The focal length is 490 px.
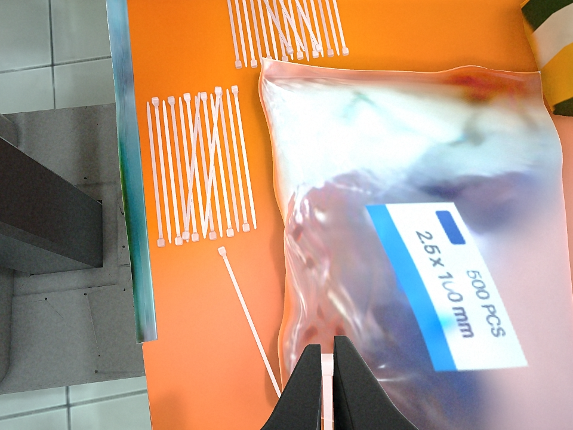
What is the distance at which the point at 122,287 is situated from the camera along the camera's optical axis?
0.856 meters

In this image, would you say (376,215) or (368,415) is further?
(376,215)

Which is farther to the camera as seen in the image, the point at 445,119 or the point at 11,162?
the point at 11,162

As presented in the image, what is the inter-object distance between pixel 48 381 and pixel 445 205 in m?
0.789

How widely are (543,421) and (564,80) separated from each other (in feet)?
0.674

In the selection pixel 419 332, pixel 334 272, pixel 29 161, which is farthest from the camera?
pixel 29 161

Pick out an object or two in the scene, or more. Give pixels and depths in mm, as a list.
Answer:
- white zip tie [154,101]: 324 mm

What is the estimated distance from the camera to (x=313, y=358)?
0.328 ft

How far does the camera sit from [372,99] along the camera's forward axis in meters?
0.290

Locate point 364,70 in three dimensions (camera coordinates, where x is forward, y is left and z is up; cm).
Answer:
(31.3, -5.1, 9.4)

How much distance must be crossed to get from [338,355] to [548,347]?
0.194 metres

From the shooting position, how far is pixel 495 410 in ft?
0.749

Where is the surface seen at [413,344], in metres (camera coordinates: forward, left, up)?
(0.231, -0.062, -0.063)

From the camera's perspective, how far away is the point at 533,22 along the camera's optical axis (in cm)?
31.8

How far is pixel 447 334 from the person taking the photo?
0.231m

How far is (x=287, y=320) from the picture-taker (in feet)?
0.898

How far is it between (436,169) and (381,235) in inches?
2.09

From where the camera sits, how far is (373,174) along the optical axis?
263mm
